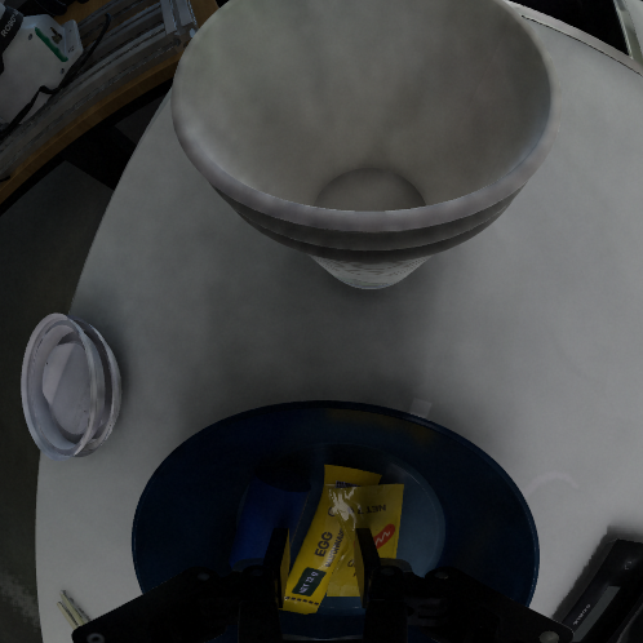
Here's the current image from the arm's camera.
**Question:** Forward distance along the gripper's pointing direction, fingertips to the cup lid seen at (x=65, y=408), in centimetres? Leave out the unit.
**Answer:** 3.8

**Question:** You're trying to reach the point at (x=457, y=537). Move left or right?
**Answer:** right

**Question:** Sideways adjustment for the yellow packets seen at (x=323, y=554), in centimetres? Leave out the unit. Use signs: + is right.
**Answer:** +0.1

